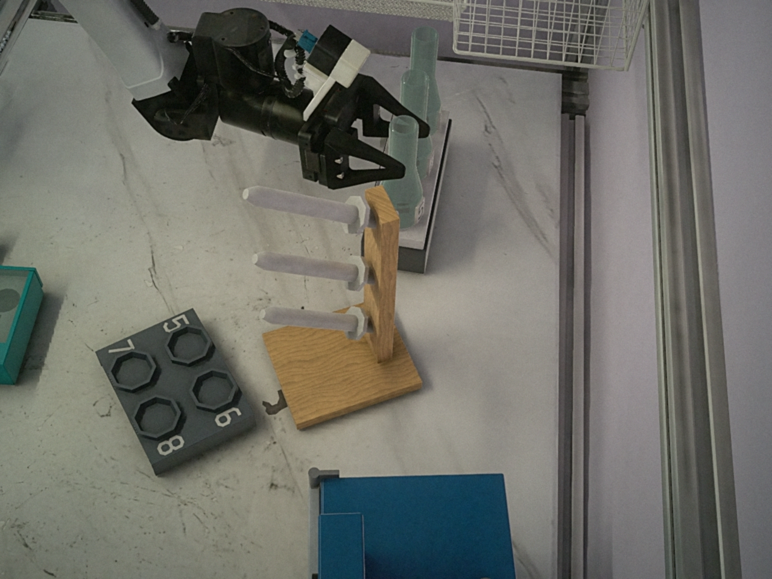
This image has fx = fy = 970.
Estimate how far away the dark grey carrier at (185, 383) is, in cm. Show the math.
Real size: about 10.4 cm
Endpoints: (125, 413), (225, 364)
Size in the image = sqrt((225 - 125)^2 + (413 - 364)^2) = 111 px
Distance = focal length * real size / size in the image = 970 * 10.4 / 111 = 90.9 cm
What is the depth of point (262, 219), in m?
1.084
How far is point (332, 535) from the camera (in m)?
0.638
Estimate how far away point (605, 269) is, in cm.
99.7
